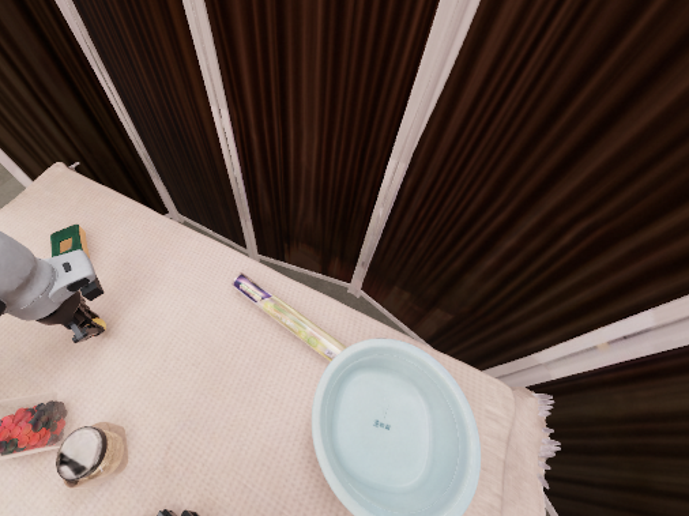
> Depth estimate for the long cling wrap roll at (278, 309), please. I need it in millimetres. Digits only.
657
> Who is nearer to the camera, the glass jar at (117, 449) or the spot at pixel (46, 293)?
spot at pixel (46, 293)
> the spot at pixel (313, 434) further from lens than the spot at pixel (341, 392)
no
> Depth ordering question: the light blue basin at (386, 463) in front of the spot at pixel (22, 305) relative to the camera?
no
